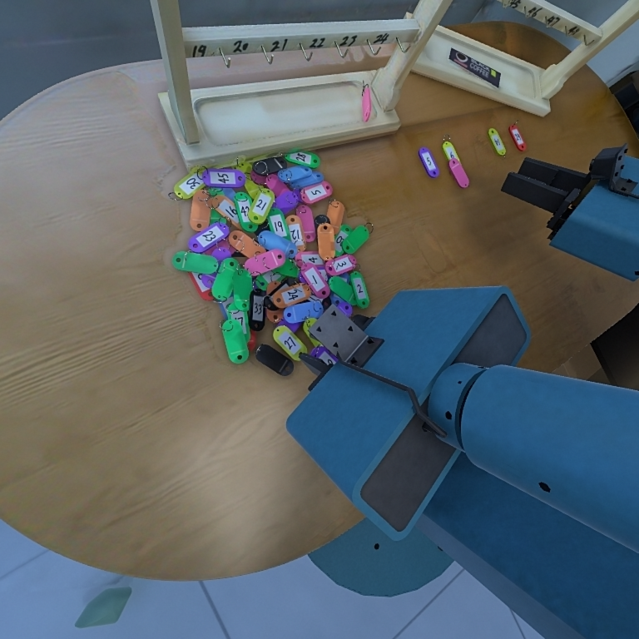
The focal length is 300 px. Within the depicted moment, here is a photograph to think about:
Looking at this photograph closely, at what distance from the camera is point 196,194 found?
339 millimetres

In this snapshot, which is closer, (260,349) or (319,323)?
(319,323)

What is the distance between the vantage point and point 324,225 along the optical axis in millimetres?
378

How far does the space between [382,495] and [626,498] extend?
0.084 meters

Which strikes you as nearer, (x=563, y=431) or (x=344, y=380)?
(x=563, y=431)

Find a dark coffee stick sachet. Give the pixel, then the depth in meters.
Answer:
(485, 72), 0.498 meters

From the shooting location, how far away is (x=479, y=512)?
0.416 metres

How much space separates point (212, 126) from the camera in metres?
0.348

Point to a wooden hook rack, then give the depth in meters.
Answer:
(295, 115), 0.384 meters

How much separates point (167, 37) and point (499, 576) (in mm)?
645

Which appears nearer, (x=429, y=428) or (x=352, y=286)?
(x=429, y=428)

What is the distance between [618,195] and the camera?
1.007 feet

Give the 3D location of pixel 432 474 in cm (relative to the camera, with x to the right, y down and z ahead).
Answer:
(5.7, 7.8, 15.0)

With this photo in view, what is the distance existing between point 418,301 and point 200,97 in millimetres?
350

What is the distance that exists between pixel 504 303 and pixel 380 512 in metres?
0.129

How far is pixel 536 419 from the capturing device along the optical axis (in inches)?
4.04

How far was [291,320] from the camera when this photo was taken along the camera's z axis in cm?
34.9

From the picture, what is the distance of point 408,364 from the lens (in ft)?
0.541

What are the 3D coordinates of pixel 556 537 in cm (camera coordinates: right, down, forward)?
(26.7, 24.7, 33.5)
